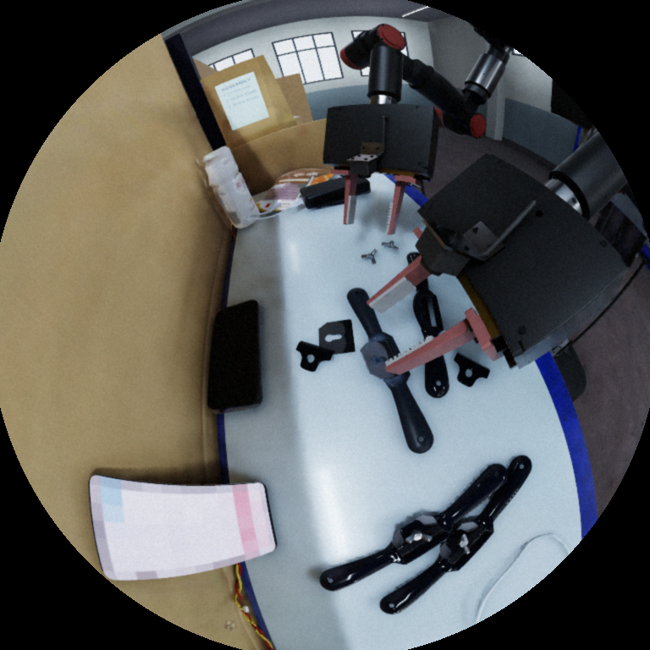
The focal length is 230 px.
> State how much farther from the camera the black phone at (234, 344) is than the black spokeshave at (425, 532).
About 0.153 m.
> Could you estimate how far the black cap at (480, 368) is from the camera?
About 0.207 m.
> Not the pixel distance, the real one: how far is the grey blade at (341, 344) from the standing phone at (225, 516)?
About 0.216 m.
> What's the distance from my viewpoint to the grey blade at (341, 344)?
About 0.263 m.
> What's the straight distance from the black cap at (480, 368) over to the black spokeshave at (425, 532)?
About 0.174 m.
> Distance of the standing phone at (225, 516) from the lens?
About 0.135 m.
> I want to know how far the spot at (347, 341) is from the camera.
About 0.263 m.
